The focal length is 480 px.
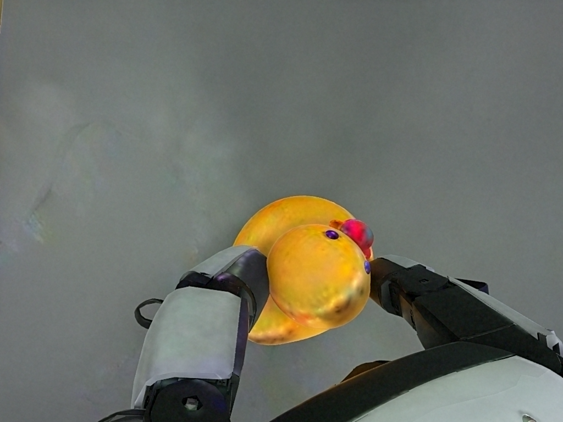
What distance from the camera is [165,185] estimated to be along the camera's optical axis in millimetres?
279

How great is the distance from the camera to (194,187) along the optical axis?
0.278m

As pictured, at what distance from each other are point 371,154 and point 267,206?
0.081m

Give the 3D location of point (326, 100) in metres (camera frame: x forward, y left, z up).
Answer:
(0.265, -0.025, 0.061)

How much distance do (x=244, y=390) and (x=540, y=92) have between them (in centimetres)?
24.8

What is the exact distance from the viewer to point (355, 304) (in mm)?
183

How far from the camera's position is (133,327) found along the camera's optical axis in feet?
0.985

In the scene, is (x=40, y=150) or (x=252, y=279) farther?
(x=40, y=150)

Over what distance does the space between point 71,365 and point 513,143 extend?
0.983ft

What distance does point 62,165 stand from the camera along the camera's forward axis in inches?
10.91

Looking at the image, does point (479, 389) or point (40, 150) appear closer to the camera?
point (479, 389)

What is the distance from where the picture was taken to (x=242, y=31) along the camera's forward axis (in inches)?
10.15

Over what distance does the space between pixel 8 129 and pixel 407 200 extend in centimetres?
23.2

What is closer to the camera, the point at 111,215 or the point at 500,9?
the point at 500,9

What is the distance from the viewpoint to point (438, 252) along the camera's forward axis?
28.4 cm

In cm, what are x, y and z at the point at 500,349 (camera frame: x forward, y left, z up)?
(11.3, -5.2, -3.3)

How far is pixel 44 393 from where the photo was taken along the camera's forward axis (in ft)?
1.025
